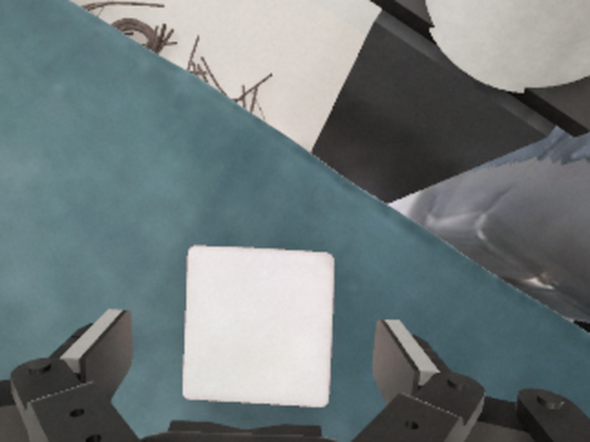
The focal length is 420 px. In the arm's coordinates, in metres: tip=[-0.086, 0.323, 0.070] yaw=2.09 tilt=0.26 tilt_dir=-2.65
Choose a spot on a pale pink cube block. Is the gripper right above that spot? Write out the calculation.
Pale pink cube block: at (263, 318)
Going straight down, the gripper lands at: (255, 315)
Gap right in the picture ~ 0.004 m
Gap up in the picture ~ -0.001 m
Picture right, in the arm's axes = (cos(yaw), sin(yaw)) = (cos(2.09), sin(2.09)) = (-0.496, 0.868)
Picture up, in the arm's axes = (-sin(yaw), cos(yaw)) = (-0.868, -0.496)
Move = gap right * picture right + gap up * picture up = 0.004 * (-0.496, 0.868) + (-0.001) * (-0.868, -0.496) = (-0.001, 0.004) m
New position = tip + move = (-0.086, 0.323) + (-0.001, 0.004) = (-0.087, 0.327) m
Distance to move = sqrt((-0.001)**2 + 0.004**2) = 0.004 m
Lined up (within 0.02 m)? 0.004 < 0.02, so yes
